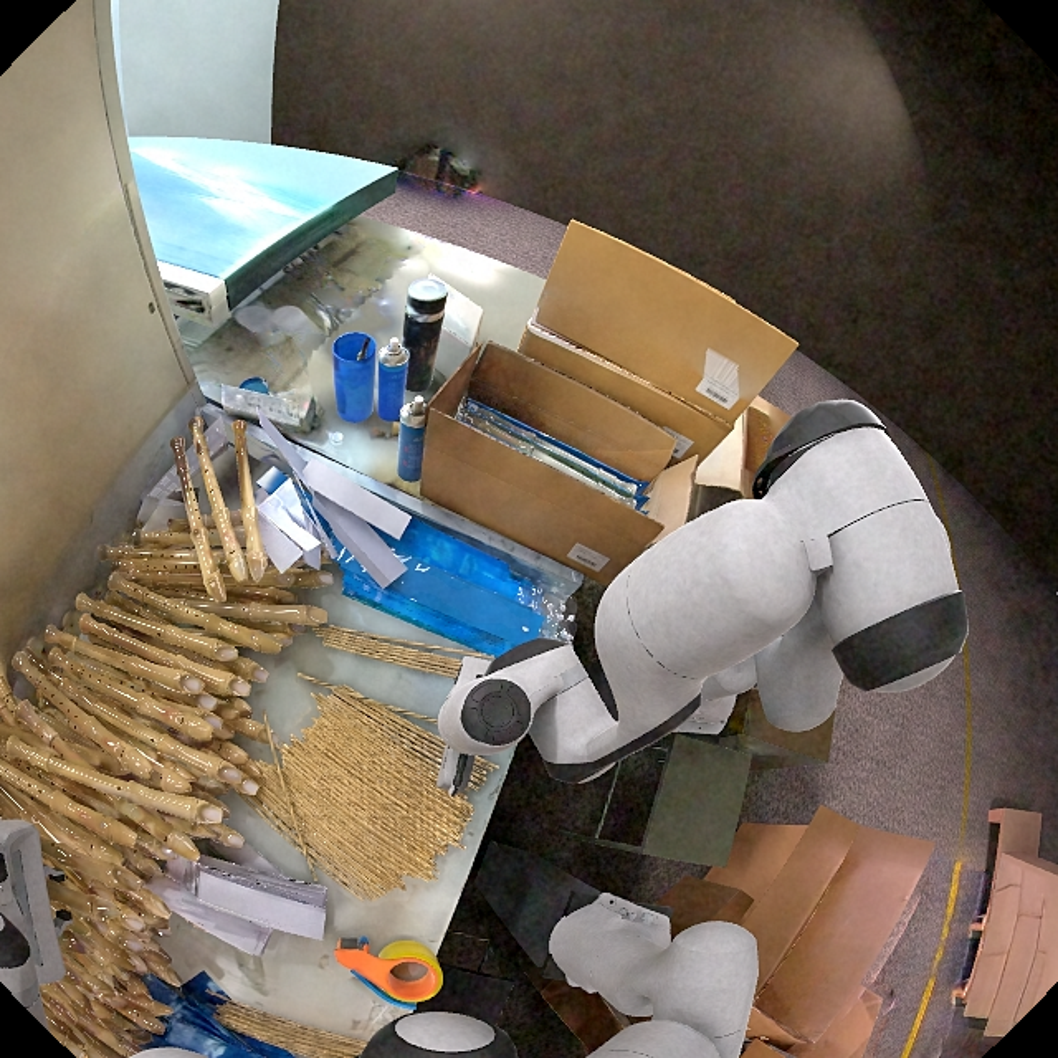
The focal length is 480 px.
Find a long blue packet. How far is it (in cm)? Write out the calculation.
Location: (635, 485)
Edges: (461, 400), (644, 489)
Size in the image = √((644 − 461)² + (489 − 400)²) = 203 px
True size ≈ 34.3 cm
Depth = focal length × true size ÷ size in the image = 480 × 34.3 ÷ 203 = 81.1 cm
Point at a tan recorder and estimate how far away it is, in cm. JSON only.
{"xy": [260, 637], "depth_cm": 63.4}
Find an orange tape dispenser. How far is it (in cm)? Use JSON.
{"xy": [359, 962], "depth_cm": 45.7}
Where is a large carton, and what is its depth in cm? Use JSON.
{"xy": [675, 333], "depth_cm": 62.6}
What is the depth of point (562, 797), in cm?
127.5
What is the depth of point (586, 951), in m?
0.502
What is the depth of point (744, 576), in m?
0.255
